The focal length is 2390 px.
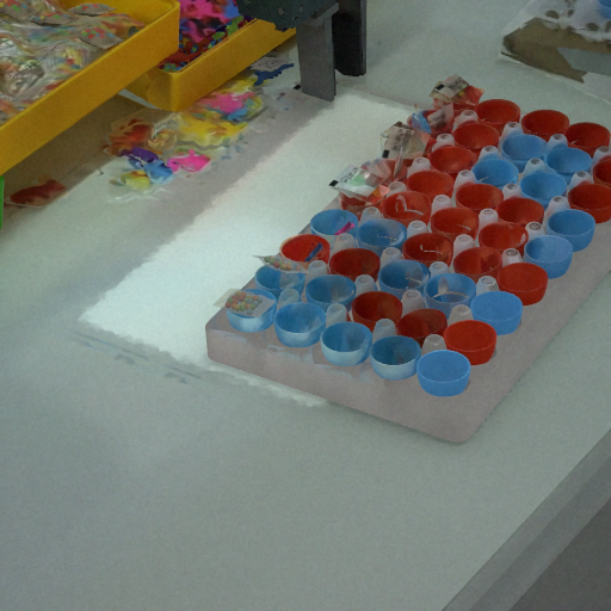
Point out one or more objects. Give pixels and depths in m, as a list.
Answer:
- plastic capsule holder (460, 408): 1.308 m
- packet (467, 93): 1.541 m
- slip (362, 185): 1.456 m

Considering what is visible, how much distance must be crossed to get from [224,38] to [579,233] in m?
0.325

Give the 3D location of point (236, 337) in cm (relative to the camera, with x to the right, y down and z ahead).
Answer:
(-3.9, 1.8, 137.0)

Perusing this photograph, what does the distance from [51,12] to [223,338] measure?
35.1cm

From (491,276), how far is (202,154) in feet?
0.847

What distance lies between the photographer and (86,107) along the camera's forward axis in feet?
5.039

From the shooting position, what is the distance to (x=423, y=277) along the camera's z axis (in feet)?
4.604

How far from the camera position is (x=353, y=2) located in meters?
1.600

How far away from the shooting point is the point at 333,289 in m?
1.400

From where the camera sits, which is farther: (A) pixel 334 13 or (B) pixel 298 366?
(A) pixel 334 13

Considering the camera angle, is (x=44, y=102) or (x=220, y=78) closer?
(x=44, y=102)

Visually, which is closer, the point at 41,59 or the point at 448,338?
the point at 448,338

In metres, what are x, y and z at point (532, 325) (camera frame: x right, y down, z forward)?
(0.130, 0.011, 1.366)

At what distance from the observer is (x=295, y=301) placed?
1377mm

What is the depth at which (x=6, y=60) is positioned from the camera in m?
1.558

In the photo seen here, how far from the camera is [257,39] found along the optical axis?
1.650 m

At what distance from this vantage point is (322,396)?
4.443ft

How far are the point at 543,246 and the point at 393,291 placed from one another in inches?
4.01
